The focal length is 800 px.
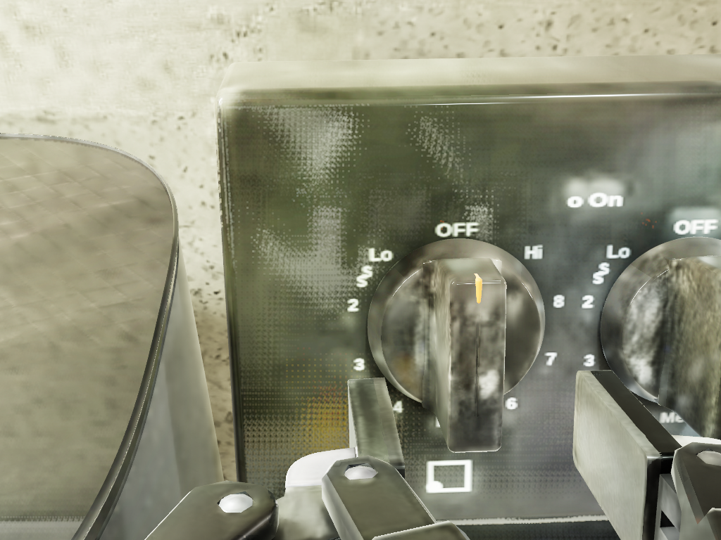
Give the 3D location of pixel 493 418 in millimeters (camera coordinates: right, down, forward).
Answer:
(36, 40, 214)

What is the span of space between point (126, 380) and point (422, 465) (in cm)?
10.8

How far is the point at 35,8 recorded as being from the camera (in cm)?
31.3

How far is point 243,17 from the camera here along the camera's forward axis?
0.317 m

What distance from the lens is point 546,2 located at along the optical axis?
1.041 feet

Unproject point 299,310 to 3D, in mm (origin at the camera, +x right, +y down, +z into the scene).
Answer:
(-19, 12, 244)

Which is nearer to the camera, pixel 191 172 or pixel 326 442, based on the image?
pixel 326 442

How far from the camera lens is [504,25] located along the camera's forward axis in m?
0.321

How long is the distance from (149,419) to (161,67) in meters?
0.181

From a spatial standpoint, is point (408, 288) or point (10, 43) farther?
point (10, 43)

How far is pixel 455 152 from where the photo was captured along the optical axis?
0.766ft

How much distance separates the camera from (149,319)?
0.212m

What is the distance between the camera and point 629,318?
9.33 inches

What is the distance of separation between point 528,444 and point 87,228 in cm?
15.7

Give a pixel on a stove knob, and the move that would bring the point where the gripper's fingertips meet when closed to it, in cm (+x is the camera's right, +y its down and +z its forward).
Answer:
(487, 325), offset (0.8, -1.7, 3.9)

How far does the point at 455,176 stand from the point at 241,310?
7.6 cm

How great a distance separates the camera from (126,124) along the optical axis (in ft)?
1.107

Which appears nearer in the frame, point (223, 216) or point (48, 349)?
point (48, 349)
